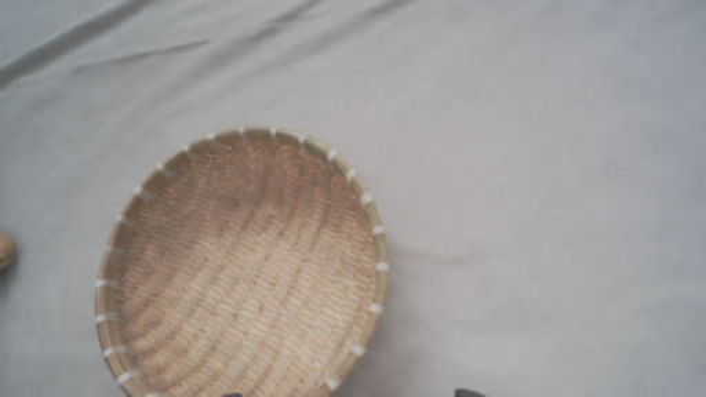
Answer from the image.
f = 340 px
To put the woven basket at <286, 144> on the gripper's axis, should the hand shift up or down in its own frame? up
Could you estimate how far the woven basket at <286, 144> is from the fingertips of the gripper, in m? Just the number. 0.295
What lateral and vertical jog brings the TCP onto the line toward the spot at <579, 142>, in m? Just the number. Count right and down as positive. [0.252, -0.117]
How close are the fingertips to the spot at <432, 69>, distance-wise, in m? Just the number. 0.433
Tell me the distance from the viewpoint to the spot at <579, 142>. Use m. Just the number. 0.379
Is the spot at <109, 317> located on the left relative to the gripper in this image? yes
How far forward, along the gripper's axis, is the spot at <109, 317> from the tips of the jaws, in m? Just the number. 0.232
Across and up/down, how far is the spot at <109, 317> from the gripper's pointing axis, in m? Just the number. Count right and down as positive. [-0.223, 0.055]
